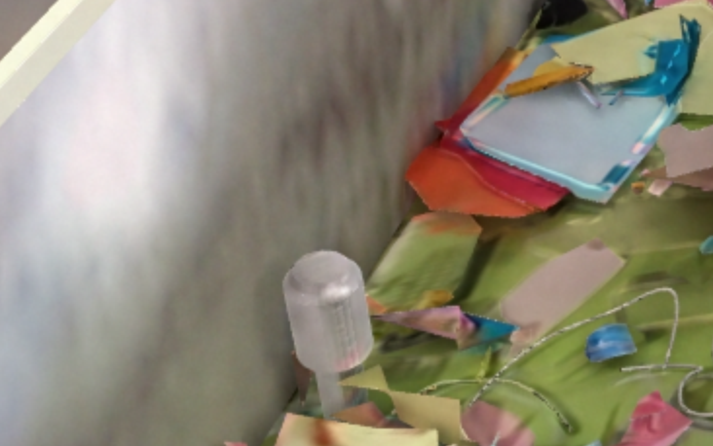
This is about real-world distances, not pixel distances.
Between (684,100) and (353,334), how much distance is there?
2.206 feet

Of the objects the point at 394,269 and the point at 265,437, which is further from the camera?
the point at 394,269

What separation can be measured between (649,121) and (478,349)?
44.1 cm

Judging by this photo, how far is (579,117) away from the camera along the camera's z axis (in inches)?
97.30

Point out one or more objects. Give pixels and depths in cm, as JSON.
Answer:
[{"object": "pale rectangular panel", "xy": [560, 123], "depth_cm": 246.1}]

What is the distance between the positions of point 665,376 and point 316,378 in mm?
365

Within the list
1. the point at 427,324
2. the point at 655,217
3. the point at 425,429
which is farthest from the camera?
the point at 655,217

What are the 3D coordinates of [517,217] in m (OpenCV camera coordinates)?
(0.188, -0.007, 2.356)

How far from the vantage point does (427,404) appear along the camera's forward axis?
2.028m

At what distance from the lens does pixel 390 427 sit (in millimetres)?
2074

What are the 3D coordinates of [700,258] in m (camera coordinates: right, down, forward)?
(0.385, 0.039, 2.252)

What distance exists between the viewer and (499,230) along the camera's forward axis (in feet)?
7.678

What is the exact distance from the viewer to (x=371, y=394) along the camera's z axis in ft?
7.053

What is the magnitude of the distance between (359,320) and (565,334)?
0.279 m

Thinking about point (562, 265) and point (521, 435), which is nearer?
point (521, 435)

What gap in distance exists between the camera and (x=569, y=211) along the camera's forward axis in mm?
2351

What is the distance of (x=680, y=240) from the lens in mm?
2281

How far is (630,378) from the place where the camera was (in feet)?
6.933
